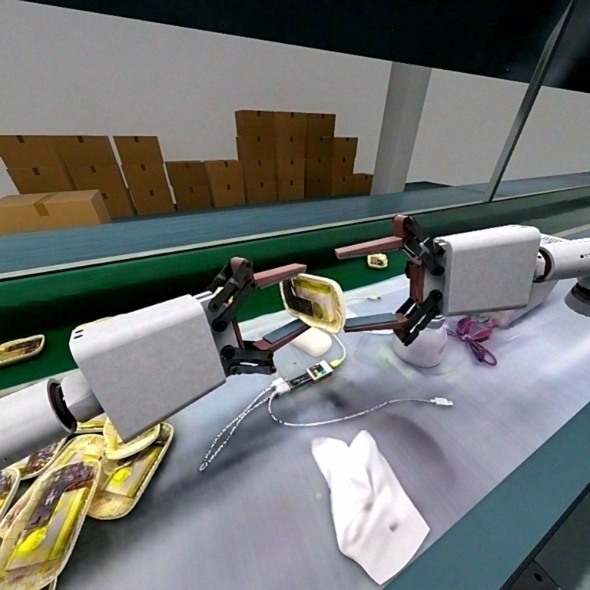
<question>I'm wondering whether the white cloth at (x=362, y=504) is less wide than 150 millimetres. Reply YES or NO.</question>
<answer>YES</answer>
<question>If you measured from the camera, would the cream rounded tray at (x=307, y=294) or the small electronic display at (x=283, y=386) be closer? Reply in plain English.</question>
<answer>Of the cream rounded tray at (x=307, y=294) and the small electronic display at (x=283, y=386), the lower depth value goes to the cream rounded tray.</answer>
<question>The white cloth at (x=362, y=504) is how far from the camera? Reply in plain English.</question>
<answer>The white cloth at (x=362, y=504) is at a depth of 265 millimetres.</answer>
